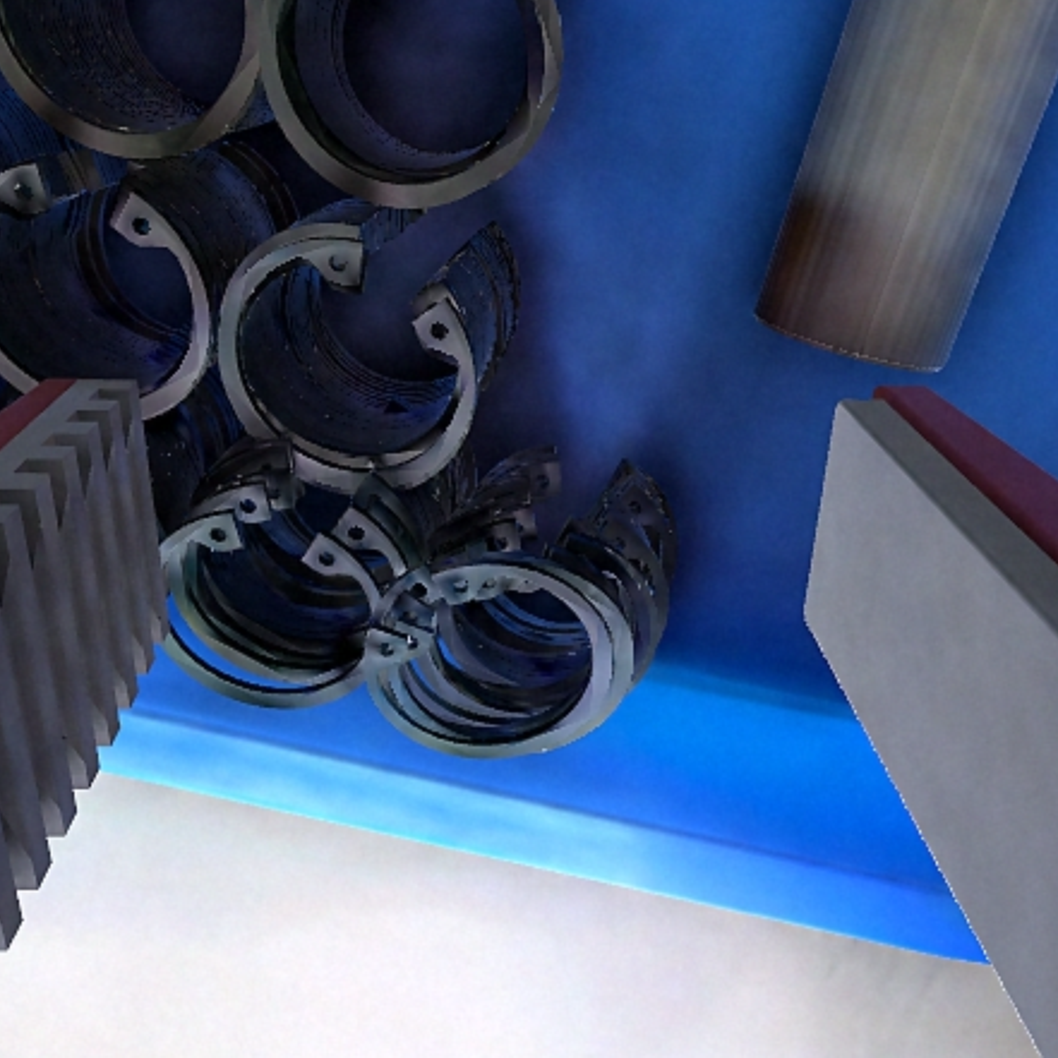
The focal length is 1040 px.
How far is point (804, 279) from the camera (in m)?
0.147
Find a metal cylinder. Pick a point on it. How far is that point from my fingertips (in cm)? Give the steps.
Where the fingertips would meet: at (488, 508), depth ≈ 7.7 cm
Metal cylinder: at (903, 118), depth ≈ 13.5 cm
Forward = object depth − fingertip depth = 13.5 − 7.7 = 5.8 cm
Right of the fingertips ≈ 5.4 cm
Down from the fingertips ≈ -4.9 cm
Distance = √(forward² + right² + down²) = √(5.8² + 5.4² + (-4.9)²) = 9.3 cm
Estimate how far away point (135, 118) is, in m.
0.142
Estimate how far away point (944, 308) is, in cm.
14.4
